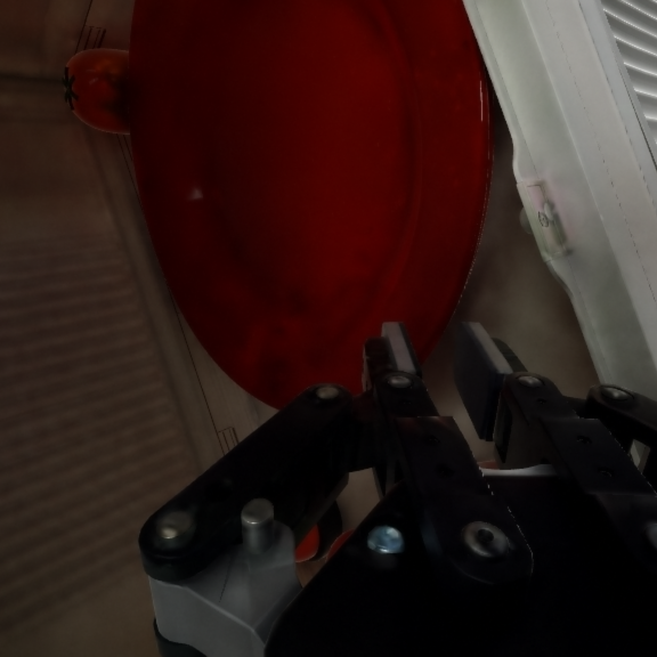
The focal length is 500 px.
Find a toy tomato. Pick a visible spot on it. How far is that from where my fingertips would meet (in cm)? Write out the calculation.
Where the fingertips would meet: at (425, 351), depth ~ 16.9 cm
Toy tomato: at (98, 89), depth ~ 30.9 cm
Ahead = object depth - fingertip depth = 30.9 - 16.9 = 14.0 cm
Right of the fingertips ~ -17.4 cm
Down from the fingertips ~ -15.5 cm
Distance = sqrt(ahead**2 + right**2 + down**2) = sqrt(14.0**2 + (-17.4)**2 + (-15.5)**2) = 27.2 cm
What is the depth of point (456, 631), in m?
0.065
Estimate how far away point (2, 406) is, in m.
0.290
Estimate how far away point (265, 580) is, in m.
0.078
